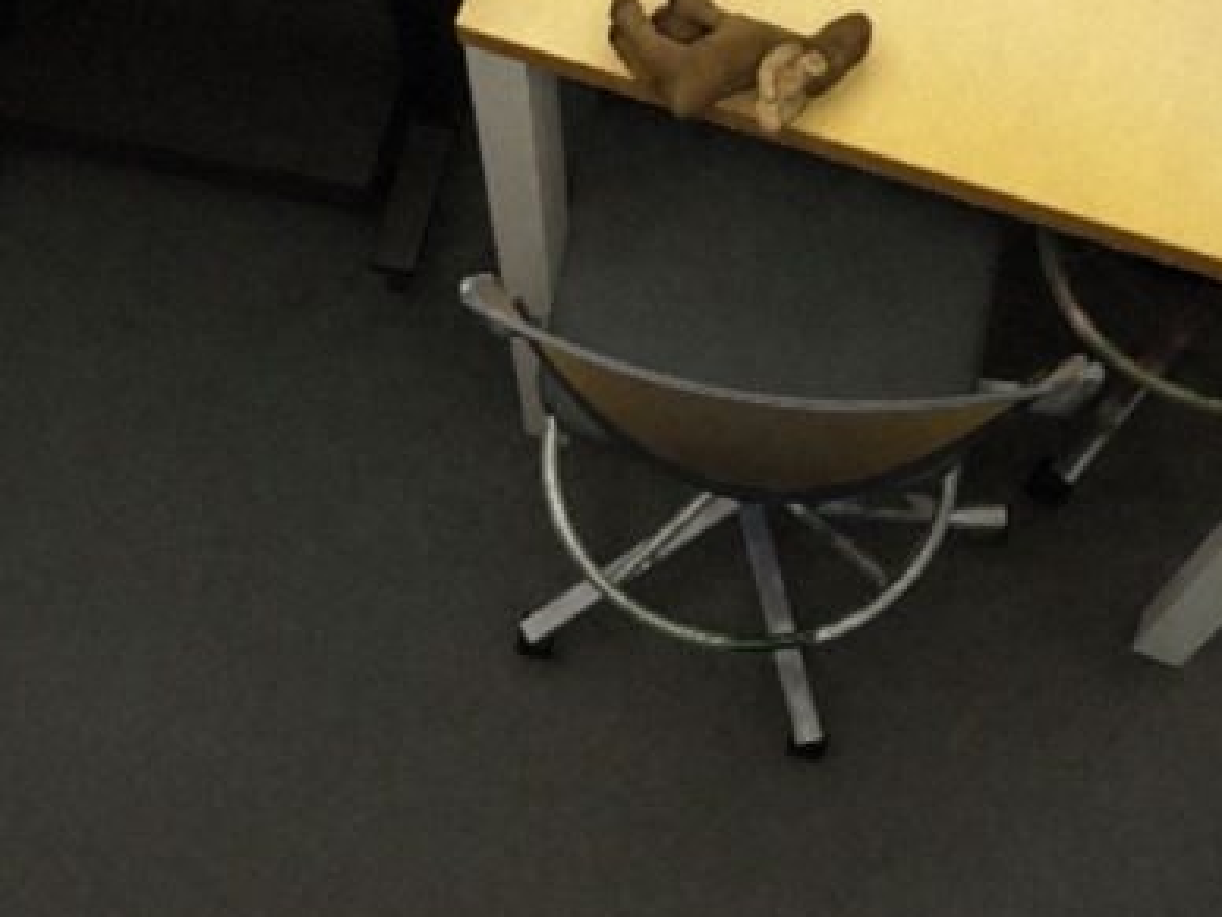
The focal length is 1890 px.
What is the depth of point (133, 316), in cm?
279.2
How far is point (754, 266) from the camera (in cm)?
186.4
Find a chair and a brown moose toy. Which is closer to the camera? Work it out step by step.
Chair: at (779, 316), depth ~ 184.5 cm
Brown moose toy: at (703, 48), depth ~ 161.2 cm
Compare the depths: 161.2 < 184.5
Closer: brown moose toy
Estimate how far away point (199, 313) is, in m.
2.779
